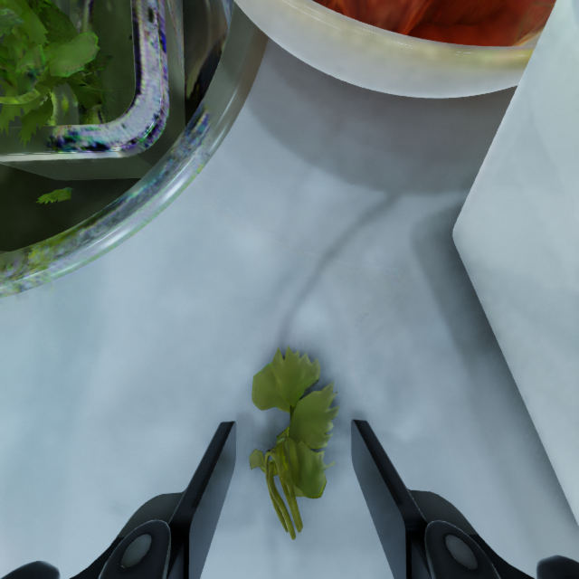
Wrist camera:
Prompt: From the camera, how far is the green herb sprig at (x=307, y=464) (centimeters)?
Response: In this image, the depth of the green herb sprig at (x=307, y=464) is roughly 8 centimeters.

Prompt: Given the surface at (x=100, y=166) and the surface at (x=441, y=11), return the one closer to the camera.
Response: In this photo, of the surface at (x=100, y=166) and the surface at (x=441, y=11), the one closer to the camera is the surface at (x=441, y=11).

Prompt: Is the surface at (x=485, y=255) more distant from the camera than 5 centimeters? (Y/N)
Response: Y.

